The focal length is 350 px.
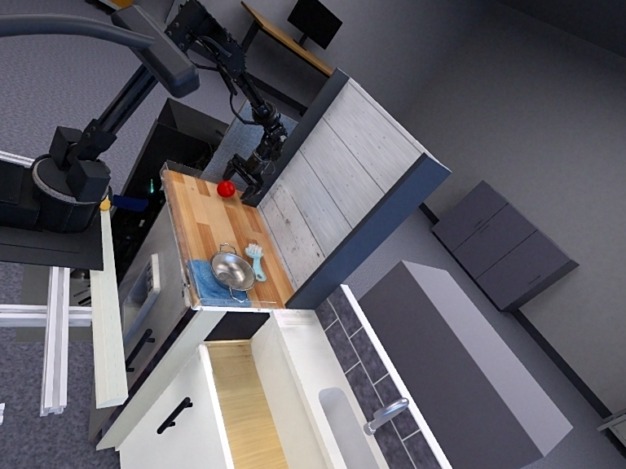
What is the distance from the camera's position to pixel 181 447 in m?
0.662

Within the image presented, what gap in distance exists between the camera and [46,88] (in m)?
1.792

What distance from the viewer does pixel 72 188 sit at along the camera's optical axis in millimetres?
485

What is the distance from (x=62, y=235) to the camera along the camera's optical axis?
51.8cm

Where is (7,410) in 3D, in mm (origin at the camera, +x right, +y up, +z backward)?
(-716, -414, -818)

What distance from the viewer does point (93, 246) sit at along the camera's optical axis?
0.540m

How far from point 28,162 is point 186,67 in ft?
1.687

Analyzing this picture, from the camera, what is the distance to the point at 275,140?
0.717m

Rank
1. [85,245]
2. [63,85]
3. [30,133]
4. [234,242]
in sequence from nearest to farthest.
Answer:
[85,245] → [234,242] → [30,133] → [63,85]

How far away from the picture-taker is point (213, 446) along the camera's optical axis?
1.928 ft

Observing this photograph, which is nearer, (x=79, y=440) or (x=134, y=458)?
(x=134, y=458)

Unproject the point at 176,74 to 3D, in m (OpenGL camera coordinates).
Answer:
(-0.108, 0.127, -0.277)

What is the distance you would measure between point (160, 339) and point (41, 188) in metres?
0.327

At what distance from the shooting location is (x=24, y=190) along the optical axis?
48.8 centimetres

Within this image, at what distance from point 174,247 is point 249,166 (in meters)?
0.235

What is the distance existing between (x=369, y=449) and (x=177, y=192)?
2.126ft

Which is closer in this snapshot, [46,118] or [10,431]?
[10,431]

